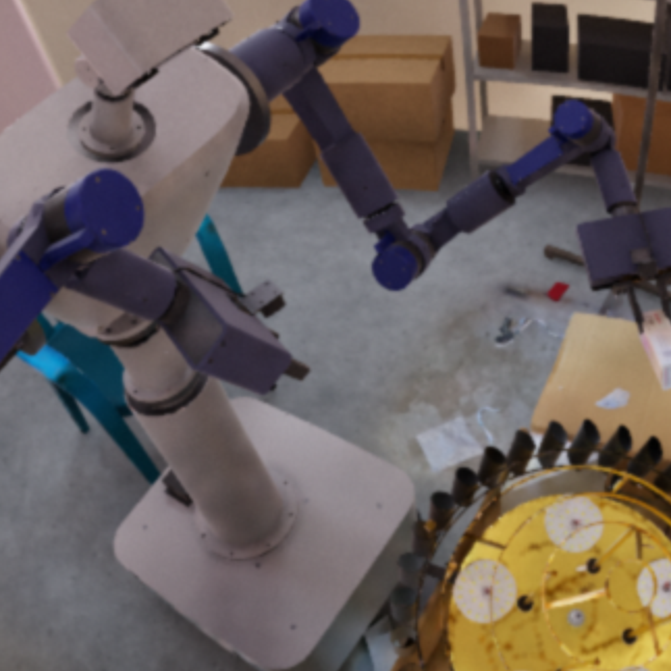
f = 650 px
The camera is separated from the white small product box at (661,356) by 0.74 m.
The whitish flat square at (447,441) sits 1.85 m from the camera.
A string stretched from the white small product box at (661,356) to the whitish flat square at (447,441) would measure 1.15 m.
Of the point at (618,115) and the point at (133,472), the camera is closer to the point at (133,472).
